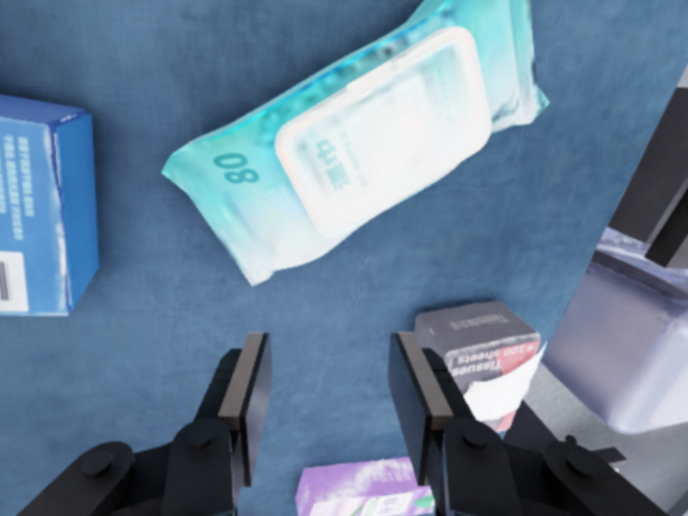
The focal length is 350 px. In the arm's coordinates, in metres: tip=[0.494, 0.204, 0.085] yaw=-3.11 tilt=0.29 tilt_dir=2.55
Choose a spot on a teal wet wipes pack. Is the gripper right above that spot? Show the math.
Teal wet wipes pack: pixel (449, 54)
Going straight down, the gripper lands at: (288, 244)
Offset right in the picture: about 0.076 m
Offset up in the picture: about 0.092 m
Picture right, in the arm's axes = (cos(yaw), sin(yaw)) = (cos(-3.11), sin(-3.11)) = (-1.000, -0.032)
Picture up, in the arm's axes = (-sin(yaw), cos(yaw)) = (0.032, -1.000)
Move = offset right * picture right + offset up * picture up = 0.076 * (-1.000, -0.032) + 0.092 * (0.032, -1.000) = (-0.073, -0.094) m
Target = tip + move = (0.494, 0.204) + (-0.073, -0.094) = (0.421, 0.110) m
Length of the move = sqrt((-0.073)^2 + (-0.094)^2) = 0.119 m
Lined up (within 0.02 m)? 0.119 >= 0.02, so no
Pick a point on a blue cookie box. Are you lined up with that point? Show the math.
Blue cookie box: pixel (11, 180)
Going straight down, the gripper lands at: (288, 244)
Offset right in the picture: about -0.114 m
Offset up in the picture: about 0.046 m
Picture right, in the arm's axes = (cos(yaw), sin(yaw)) = (cos(-3.11), sin(-3.11)) = (-1.000, -0.032)
Picture up, in the arm's axes = (-sin(yaw), cos(yaw)) = (0.032, -1.000)
Move = offset right * picture right + offset up * picture up = -0.114 * (-1.000, -0.032) + 0.046 * (0.032, -1.000) = (0.115, -0.042) m
Target = tip + move = (0.494, 0.204) + (0.115, -0.042) = (0.609, 0.162) m
Length of the move = sqrt(0.115^2 + (-0.042)^2) = 0.122 m
Lined up (within 0.02 m)? 0.122 >= 0.02, so no
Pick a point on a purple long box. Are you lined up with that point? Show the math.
Purple long box: pixel (359, 502)
Going straight down, the gripper lands at: (288, 244)
Offset right in the picture: about 0.060 m
Offset up in the picture: about -0.309 m
Picture right, in the arm's axes = (cos(yaw), sin(yaw)) = (cos(-3.11), sin(-3.11)) = (-1.000, -0.032)
Picture up, in the arm's axes = (-sin(yaw), cos(yaw)) = (0.032, -1.000)
Move = offset right * picture right + offset up * picture up = 0.060 * (-1.000, -0.032) + (-0.309) * (0.032, -1.000) = (-0.070, 0.307) m
Target = tip + move = (0.494, 0.204) + (-0.070, 0.307) = (0.424, 0.511) m
Length of the move = sqrt((-0.070)^2 + 0.307^2) = 0.315 m
Lined up (within 0.02 m)? 0.315 >= 0.02, so no
